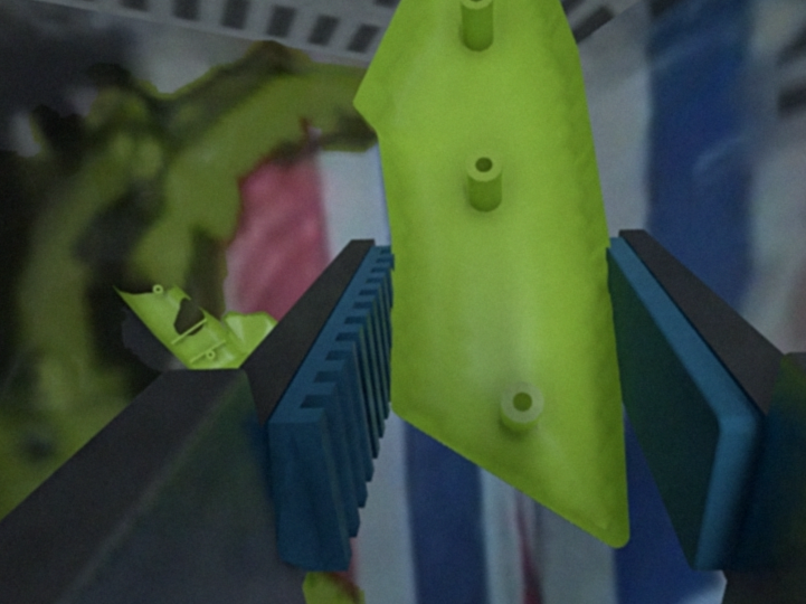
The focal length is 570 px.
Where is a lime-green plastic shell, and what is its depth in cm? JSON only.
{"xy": [499, 375], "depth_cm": 8.3}
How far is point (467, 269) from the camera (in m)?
0.09
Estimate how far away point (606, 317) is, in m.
0.08
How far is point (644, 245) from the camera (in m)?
0.08
